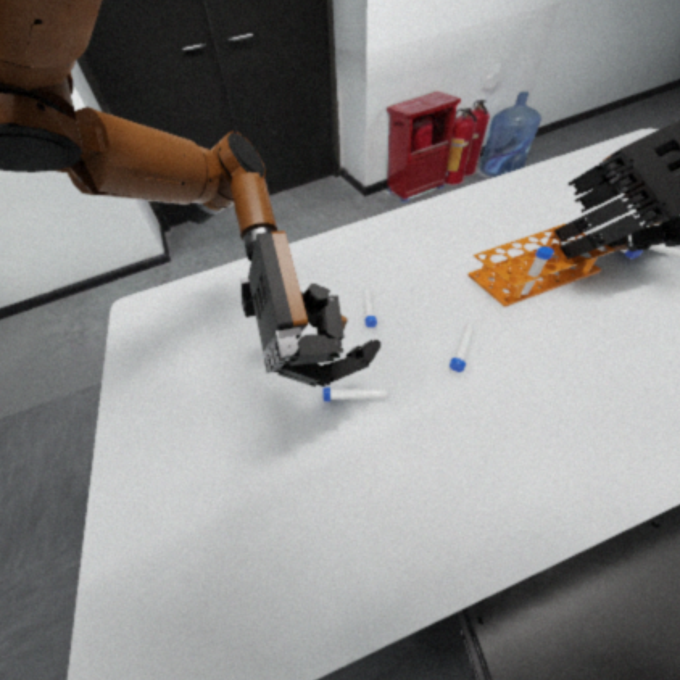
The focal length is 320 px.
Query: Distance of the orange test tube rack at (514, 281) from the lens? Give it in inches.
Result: 26.3 inches
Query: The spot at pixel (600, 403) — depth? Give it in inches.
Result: 20.9 inches
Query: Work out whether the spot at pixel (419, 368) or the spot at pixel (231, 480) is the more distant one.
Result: The spot at pixel (419, 368)
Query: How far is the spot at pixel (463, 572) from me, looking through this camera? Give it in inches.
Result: 16.3 inches
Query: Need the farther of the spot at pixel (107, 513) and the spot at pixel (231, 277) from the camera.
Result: The spot at pixel (231, 277)
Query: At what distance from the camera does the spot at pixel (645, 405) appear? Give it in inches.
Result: 20.8 inches
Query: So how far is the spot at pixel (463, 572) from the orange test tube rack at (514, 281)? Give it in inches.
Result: 19.1 inches
